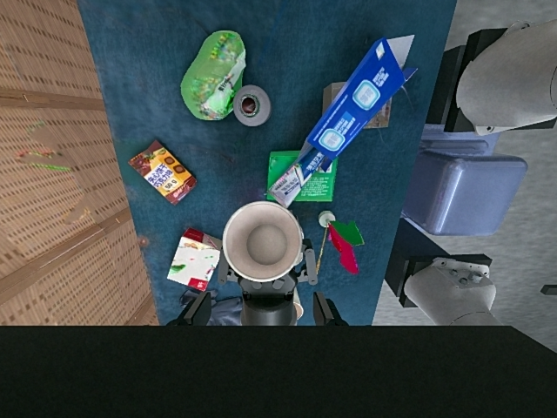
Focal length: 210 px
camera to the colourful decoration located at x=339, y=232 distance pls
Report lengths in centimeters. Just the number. 45.0
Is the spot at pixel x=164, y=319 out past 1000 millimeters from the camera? No.
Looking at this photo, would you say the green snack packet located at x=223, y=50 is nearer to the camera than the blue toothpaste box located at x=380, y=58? No.
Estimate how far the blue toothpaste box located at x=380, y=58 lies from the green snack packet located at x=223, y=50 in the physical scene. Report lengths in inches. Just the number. 10.2
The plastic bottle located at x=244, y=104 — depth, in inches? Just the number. 15.6
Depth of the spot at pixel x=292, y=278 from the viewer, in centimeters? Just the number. 28.4
